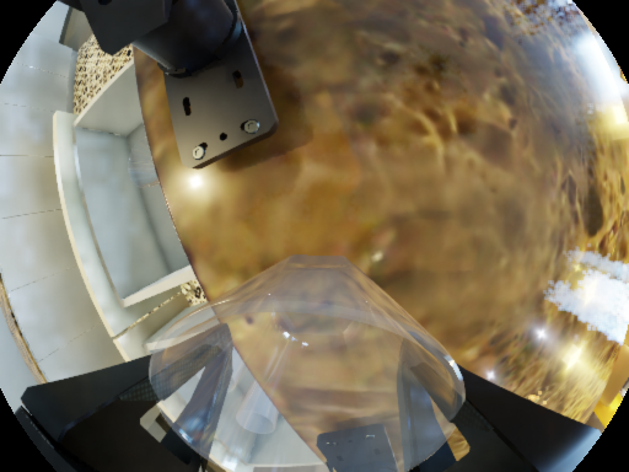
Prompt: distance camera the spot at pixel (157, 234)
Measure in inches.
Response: 15.7

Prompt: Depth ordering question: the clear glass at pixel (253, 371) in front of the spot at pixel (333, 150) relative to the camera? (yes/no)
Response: Yes

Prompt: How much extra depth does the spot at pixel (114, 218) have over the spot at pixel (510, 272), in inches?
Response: 5.8

